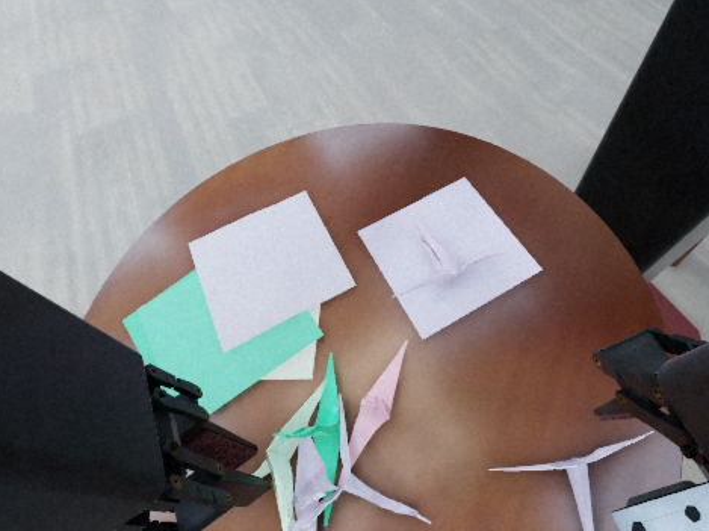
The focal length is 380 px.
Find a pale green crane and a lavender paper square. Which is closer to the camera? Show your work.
Pale green crane: pixel (278, 468), depth ≈ 31.5 cm
Lavender paper square: pixel (257, 277), depth ≈ 41.3 cm
Depths: 31.5 < 41.3
Closer to the camera: pale green crane
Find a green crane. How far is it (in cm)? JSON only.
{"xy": [327, 407], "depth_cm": 34.6}
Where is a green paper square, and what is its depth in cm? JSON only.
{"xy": [186, 307], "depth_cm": 40.5}
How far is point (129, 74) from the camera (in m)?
1.56
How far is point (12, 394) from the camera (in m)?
0.14
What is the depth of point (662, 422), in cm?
15.1
